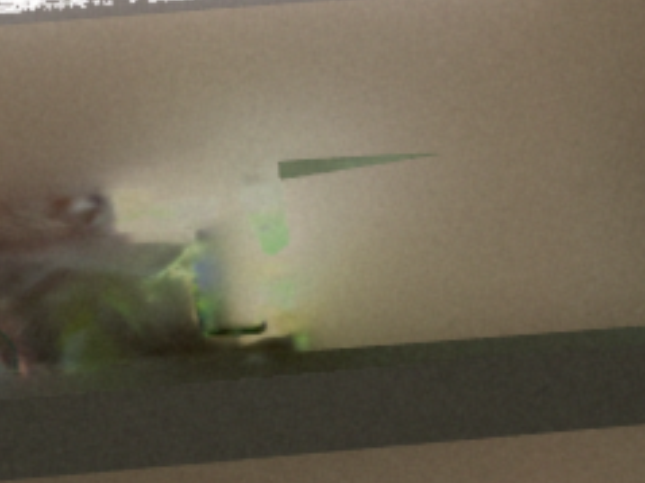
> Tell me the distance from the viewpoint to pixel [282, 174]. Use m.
3.93 m
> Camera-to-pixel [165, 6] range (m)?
3.72 m
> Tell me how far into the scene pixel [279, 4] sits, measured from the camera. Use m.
3.73 m
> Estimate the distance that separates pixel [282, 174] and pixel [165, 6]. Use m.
0.25 m
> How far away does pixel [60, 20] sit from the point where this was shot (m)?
3.72 m
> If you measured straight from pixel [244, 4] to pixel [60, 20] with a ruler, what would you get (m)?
0.12 m
